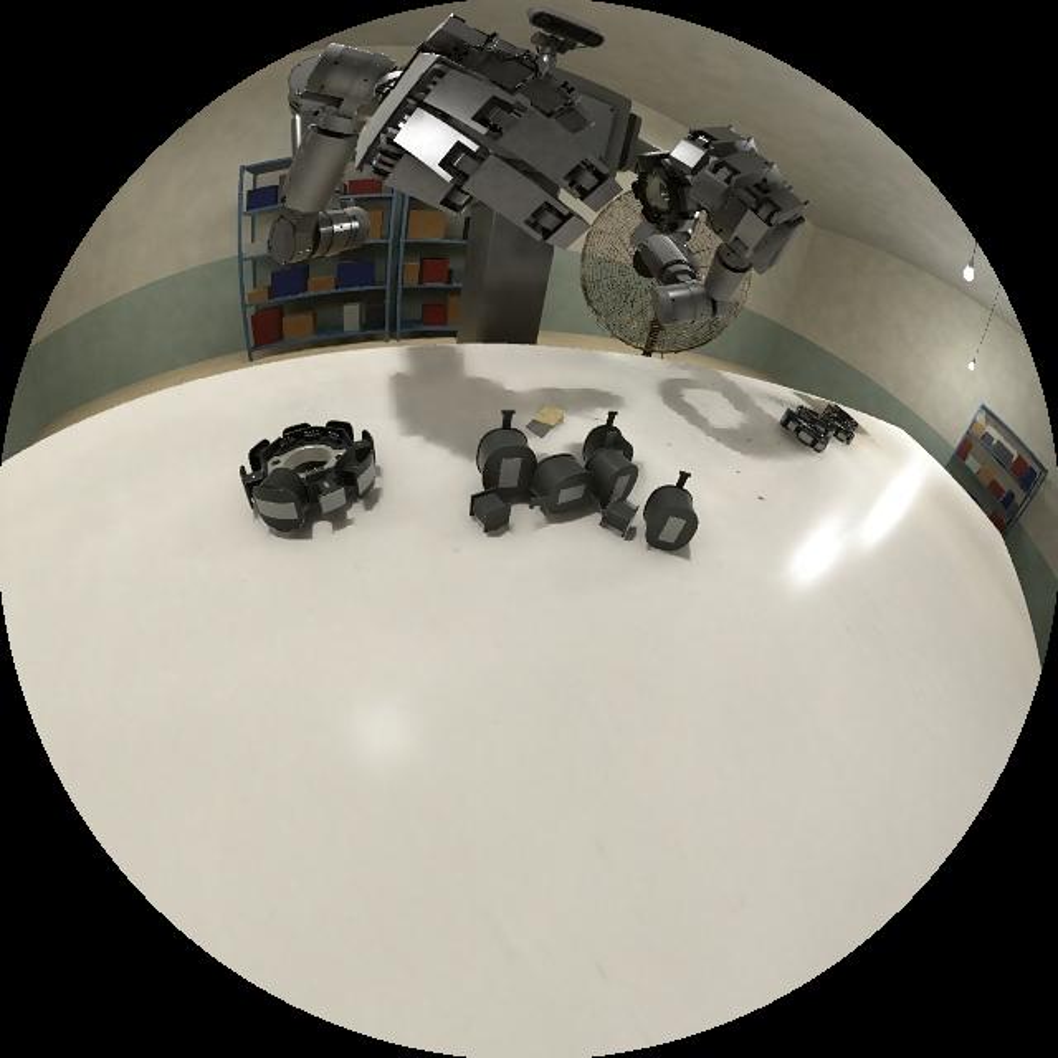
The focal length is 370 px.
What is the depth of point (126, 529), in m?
0.138
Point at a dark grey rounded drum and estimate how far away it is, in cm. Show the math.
Location: (511, 473)
Edge pixels: (490, 430), (519, 494)
Apparent size = sqrt((519 - 490)^2 + (494 - 430)^2) = 70 px
True size: about 4.1 cm
Depth = focal length * true size / apparent size = 370 * 4.1 / 70 = 21.7 cm
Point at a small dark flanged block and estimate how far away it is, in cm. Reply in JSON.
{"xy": [495, 513], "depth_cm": 18.7}
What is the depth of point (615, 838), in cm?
9.5
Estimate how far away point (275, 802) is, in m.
0.081
